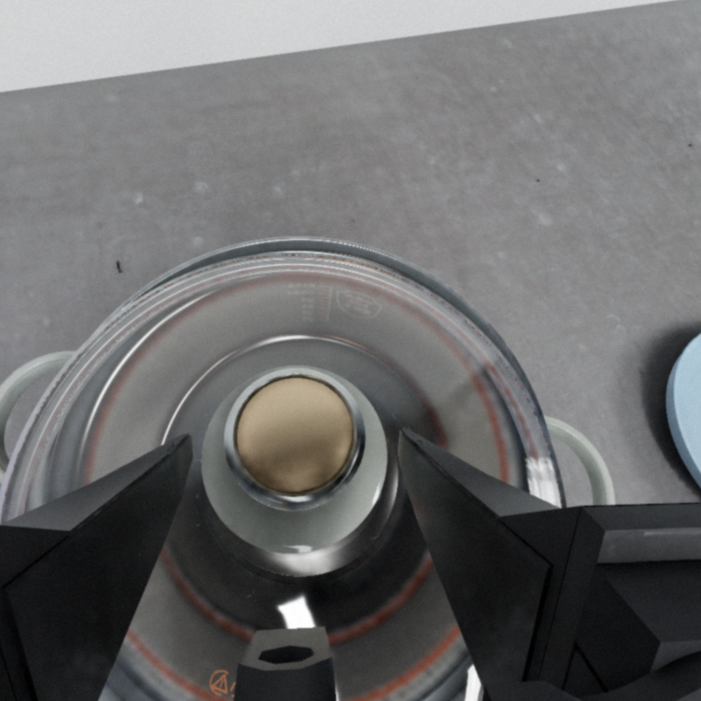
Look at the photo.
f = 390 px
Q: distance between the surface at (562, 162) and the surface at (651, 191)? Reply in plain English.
~104 mm
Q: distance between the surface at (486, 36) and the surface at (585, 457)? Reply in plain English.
~606 mm
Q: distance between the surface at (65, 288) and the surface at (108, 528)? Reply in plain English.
~345 mm
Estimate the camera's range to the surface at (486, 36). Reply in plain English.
About 549 mm.
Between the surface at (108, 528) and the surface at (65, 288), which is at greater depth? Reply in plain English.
My answer is the surface at (65, 288).
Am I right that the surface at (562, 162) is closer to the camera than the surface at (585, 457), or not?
No
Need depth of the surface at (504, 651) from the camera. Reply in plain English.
Roughly 79 mm from the viewpoint.
